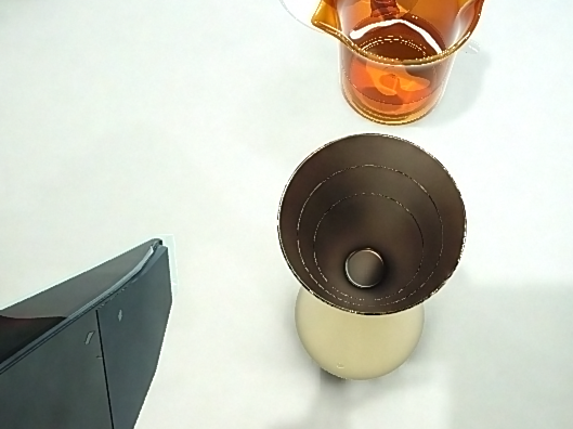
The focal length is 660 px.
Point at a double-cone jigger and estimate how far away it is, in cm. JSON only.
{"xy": [339, 237], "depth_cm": 18.9}
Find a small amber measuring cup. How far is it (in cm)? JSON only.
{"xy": [412, 37], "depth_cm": 29.7}
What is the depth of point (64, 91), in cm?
30.6
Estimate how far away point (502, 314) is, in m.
0.268
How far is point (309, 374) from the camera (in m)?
0.259
